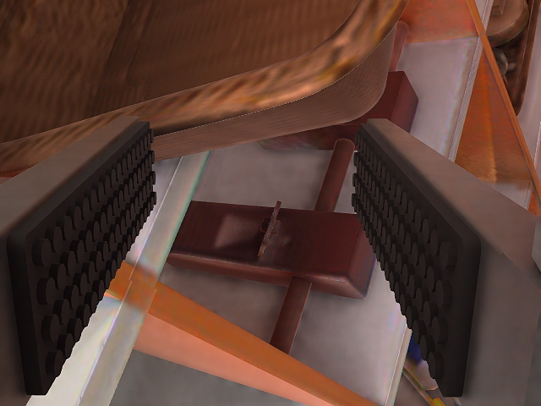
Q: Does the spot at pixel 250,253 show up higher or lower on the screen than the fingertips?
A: Lower.
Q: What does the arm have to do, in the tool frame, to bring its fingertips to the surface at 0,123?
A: Left by 13.3 centimeters, down by 2.0 centimeters, forward by 17.0 centimeters.
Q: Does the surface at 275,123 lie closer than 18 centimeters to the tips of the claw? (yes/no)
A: Yes.
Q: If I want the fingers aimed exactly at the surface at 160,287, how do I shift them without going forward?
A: Left by 4.6 centimeters, down by 8.6 centimeters.
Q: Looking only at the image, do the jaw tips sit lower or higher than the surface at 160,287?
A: Higher.
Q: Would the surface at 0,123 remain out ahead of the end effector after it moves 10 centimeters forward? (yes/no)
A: Yes.
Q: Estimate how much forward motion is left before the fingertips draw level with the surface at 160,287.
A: 11.4 centimeters.
